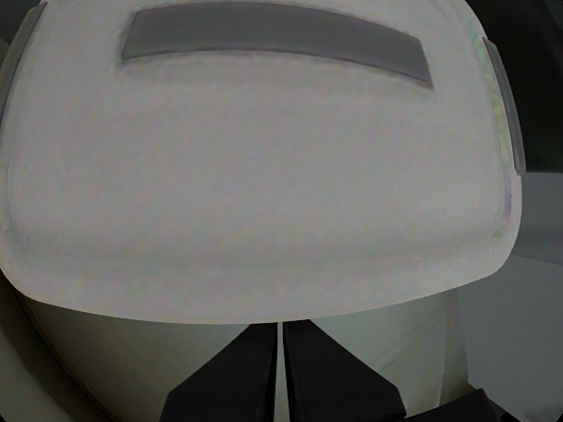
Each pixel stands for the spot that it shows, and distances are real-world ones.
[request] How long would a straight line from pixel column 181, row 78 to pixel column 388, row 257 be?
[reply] 3.5 inches
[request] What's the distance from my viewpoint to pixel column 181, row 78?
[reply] 2.5 inches
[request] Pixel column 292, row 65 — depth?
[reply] 2.7 inches
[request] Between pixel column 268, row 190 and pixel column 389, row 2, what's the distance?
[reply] 4.3 inches
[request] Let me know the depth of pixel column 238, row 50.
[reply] 2.6 inches
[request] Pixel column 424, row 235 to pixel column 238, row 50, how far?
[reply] 3.7 inches
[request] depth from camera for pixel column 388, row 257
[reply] 3.0 inches
